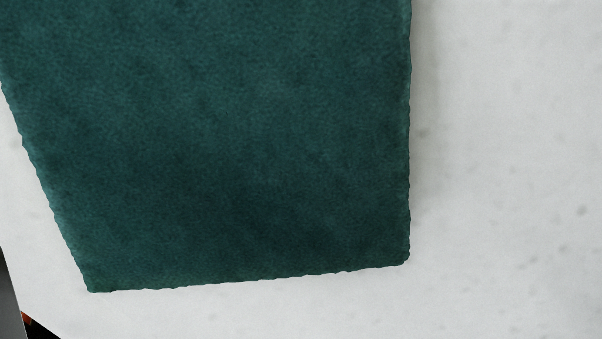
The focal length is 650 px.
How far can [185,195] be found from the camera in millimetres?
124

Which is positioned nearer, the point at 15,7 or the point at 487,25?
the point at 15,7

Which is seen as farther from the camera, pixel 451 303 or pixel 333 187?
pixel 451 303

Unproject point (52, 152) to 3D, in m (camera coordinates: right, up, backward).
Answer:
(-0.045, 0.003, -0.118)

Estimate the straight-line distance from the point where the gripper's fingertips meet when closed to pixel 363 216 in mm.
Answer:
31

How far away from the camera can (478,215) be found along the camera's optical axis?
153mm

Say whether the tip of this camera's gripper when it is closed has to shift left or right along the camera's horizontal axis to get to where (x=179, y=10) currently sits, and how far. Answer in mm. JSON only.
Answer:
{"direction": "left", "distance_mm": 24}

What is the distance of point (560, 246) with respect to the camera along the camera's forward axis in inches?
6.27

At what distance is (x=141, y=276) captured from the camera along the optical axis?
0.138 meters

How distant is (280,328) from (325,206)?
0.058 m

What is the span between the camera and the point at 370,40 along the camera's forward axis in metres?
0.107

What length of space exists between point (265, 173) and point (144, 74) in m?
0.028

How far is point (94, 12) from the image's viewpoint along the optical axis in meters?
0.103

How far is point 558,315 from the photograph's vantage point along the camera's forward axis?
0.172 metres

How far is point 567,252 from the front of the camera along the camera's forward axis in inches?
6.31

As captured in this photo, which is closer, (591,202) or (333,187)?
(333,187)

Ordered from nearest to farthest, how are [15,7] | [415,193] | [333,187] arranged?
[15,7]
[333,187]
[415,193]

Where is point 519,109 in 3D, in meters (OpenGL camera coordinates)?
(0.046, 0.013, -0.138)

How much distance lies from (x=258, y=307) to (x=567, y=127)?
86 millimetres

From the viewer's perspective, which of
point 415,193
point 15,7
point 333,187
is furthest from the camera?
point 415,193

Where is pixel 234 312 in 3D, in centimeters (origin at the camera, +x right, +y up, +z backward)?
(-1.7, -3.7, -16.9)

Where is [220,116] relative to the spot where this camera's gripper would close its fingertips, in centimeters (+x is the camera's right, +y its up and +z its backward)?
(-1.8, 2.0, -1.4)

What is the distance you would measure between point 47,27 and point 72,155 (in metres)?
0.024

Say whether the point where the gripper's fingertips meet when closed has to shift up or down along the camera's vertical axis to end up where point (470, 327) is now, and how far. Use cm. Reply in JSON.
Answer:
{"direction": "down", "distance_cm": 3.1}

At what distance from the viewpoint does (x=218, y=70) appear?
109 millimetres

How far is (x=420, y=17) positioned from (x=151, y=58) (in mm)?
52
